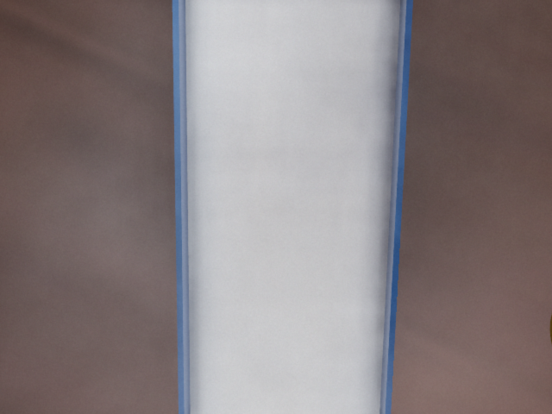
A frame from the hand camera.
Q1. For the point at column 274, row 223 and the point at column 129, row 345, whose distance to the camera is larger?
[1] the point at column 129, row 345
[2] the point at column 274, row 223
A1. 1

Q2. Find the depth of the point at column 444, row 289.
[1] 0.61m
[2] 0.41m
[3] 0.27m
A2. 3

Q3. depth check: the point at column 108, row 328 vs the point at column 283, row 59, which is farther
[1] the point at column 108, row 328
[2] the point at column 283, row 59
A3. 1

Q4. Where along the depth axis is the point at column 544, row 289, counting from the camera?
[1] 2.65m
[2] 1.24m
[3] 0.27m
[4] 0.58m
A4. 3

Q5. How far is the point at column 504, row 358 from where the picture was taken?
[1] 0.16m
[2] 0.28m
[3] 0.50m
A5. 2

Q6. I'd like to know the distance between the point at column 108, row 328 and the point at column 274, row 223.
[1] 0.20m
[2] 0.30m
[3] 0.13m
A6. 1

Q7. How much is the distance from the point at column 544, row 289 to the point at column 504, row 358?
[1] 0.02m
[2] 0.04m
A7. 2

